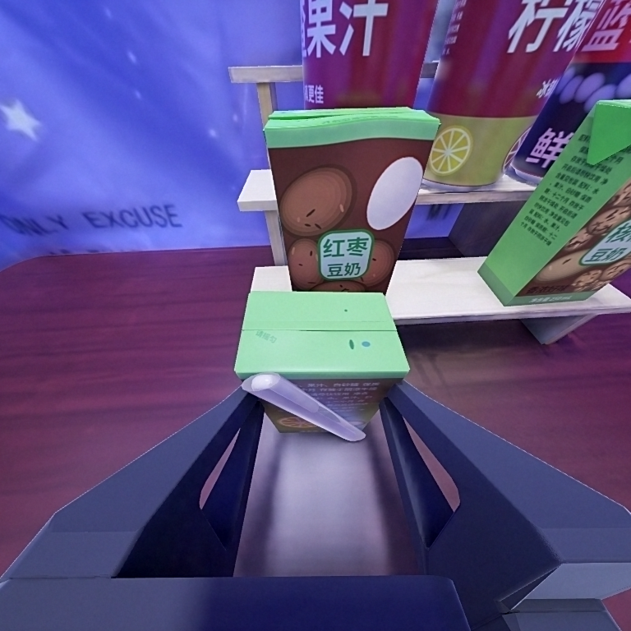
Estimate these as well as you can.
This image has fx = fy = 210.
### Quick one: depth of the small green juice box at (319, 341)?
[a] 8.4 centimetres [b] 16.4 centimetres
[a]

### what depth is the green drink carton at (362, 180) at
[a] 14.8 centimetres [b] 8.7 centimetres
[b]

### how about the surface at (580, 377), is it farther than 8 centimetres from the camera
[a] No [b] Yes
[b]

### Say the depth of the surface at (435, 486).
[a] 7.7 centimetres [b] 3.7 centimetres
[a]

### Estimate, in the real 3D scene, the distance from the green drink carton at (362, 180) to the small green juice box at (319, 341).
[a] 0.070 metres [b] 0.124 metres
[a]

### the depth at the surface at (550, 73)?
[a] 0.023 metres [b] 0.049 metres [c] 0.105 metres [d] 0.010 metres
[c]

